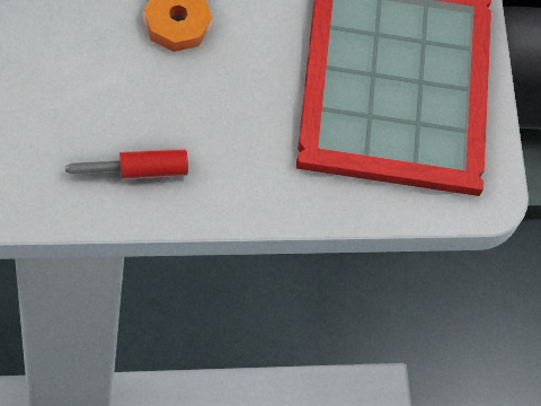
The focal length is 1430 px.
Please tell me the depth of point column 515, row 298 as seen from the camera.
[A] 0.46 m
[B] 1.65 m
[C] 0.25 m
[D] 0.87 m
Answer: B
Is the distance from the camera to point column 140, row 266 greater than the distance to point column 123, row 213?
[A] No
[B] Yes
Answer: B
Work out how far point column 284, row 280 is from the camera's viewpoint.
[A] 1.08 m
[B] 1.62 m
Answer: B
depth from camera for point column 91, row 138
[A] 1.43 m
[B] 2.26 m
[C] 0.91 m
Answer: C
I'd like to know the distance between point column 284, row 280 and point column 123, row 213.
[A] 0.38 m
[B] 0.75 m
[C] 1.49 m
Answer: B
Which is further into the scene, point column 526, row 335 or point column 340, row 205?
[A] point column 526, row 335
[B] point column 340, row 205
Answer: A
